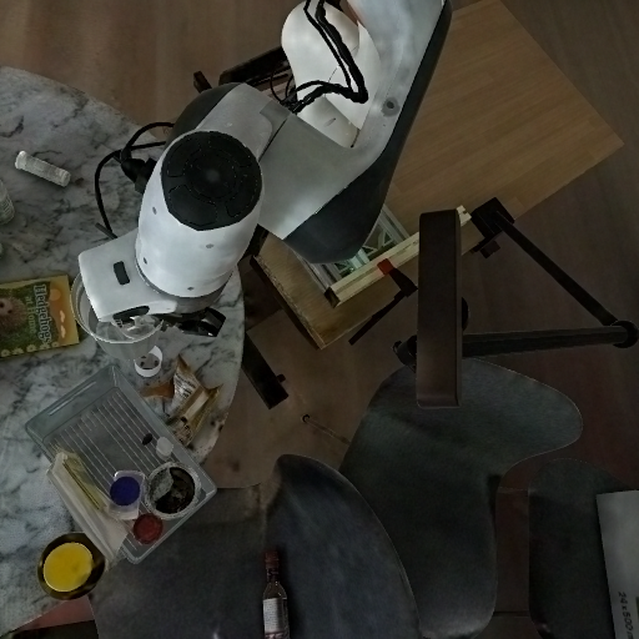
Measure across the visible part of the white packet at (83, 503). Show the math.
Actual size ≈ 14.3 cm
Endpoints: (48, 468), (122, 542)
Size in pixels = √((122 − 48)² + (542 − 468)²) = 105 px
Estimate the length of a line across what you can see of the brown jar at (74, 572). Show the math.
Actual size ≈ 8.3 cm
Endpoints: (47, 545), (92, 590)
Size in pixels = √((92 − 47)² + (590 − 545)²) = 64 px
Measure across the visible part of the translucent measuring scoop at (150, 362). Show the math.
Actual size ≈ 5.1 cm
Endpoints: (137, 371), (162, 355)
Size in pixels = √((162 − 137)² + (371 − 355)²) = 30 px
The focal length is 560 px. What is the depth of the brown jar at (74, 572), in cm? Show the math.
Depth = focal length × actual size / size in pixels = 560 × 8.3 / 64 = 72.6 cm
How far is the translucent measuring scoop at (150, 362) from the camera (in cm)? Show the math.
Depth = focal length × actual size / size in pixels = 560 × 5.1 / 30 = 95.2 cm
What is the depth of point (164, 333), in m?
1.004
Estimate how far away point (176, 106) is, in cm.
208.4
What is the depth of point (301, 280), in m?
1.152
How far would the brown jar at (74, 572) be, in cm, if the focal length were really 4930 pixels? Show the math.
Depth = focal length × actual size / size in pixels = 4930 × 8.3 / 64 = 639.4 cm
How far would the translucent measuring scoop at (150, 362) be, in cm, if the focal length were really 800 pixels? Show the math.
Depth = focal length × actual size / size in pixels = 800 × 5.1 / 30 = 136.0 cm
